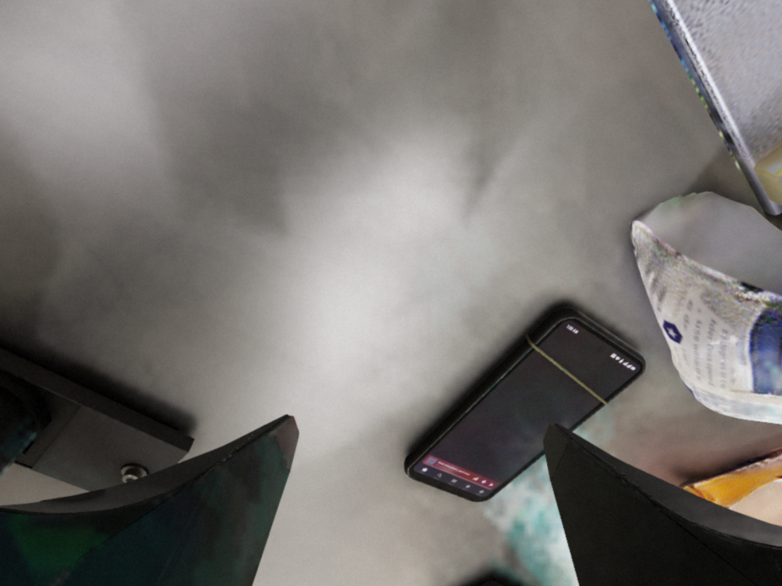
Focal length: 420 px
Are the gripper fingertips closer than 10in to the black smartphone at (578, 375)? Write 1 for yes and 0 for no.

1

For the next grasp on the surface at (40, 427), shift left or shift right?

left

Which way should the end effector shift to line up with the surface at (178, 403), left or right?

left

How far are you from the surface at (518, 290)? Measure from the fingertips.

4.8in

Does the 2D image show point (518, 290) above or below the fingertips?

above

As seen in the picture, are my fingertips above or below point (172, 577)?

above

